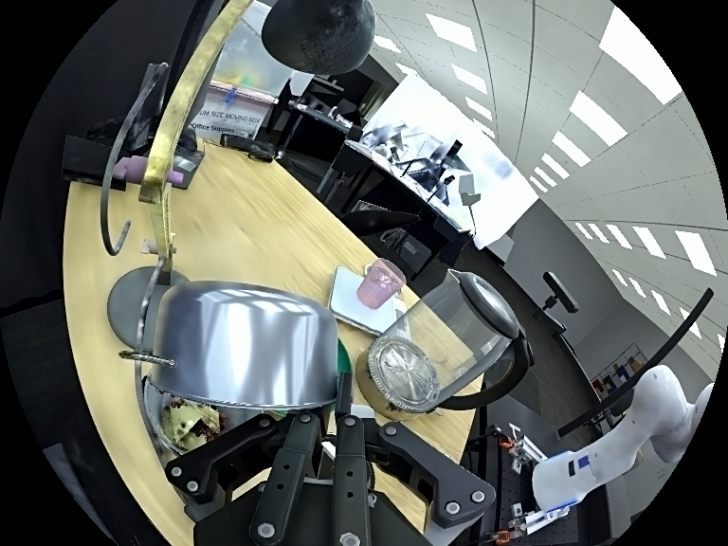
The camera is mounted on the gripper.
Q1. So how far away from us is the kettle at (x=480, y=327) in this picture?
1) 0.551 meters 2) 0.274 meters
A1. 2) 0.274 meters

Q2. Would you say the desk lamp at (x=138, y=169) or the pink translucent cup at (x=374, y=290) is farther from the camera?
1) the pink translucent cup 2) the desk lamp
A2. 1) the pink translucent cup

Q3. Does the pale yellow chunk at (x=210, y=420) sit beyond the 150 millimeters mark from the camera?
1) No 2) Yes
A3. 2) Yes

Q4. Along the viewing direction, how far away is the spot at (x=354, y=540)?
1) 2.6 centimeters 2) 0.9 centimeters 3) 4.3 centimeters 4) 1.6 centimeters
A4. 3) 4.3 centimeters

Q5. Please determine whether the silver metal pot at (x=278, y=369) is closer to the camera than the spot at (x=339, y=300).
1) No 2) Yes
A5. 2) Yes

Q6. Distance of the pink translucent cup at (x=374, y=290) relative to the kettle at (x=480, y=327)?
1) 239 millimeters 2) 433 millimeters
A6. 1) 239 millimeters

